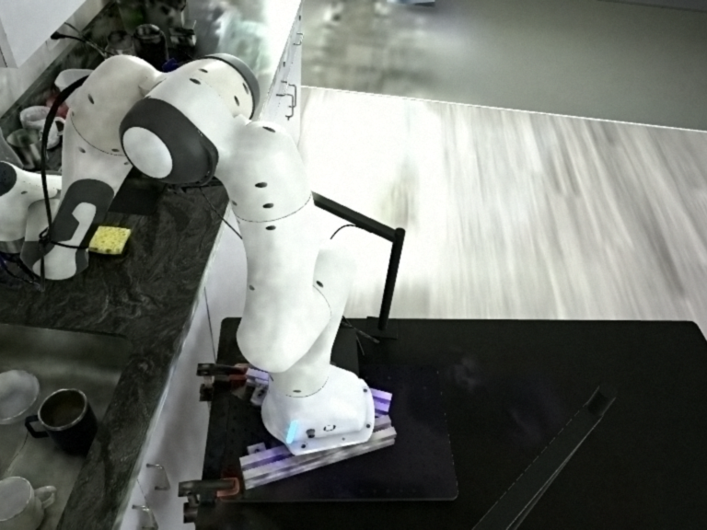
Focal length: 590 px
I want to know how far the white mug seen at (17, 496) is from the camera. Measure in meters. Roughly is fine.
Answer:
1.0 m
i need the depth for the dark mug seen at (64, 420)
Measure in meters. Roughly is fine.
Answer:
1.2 m
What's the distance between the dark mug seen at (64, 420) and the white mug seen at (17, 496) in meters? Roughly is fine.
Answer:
0.2 m
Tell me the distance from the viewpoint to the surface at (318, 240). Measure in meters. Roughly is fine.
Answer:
0.8 m
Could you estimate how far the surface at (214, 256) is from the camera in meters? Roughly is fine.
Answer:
1.4 m
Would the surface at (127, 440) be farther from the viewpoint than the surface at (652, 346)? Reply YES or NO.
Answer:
NO
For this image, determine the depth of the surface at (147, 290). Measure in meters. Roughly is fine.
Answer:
1.3 m
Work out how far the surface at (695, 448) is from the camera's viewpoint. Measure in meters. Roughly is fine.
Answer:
1.3 m
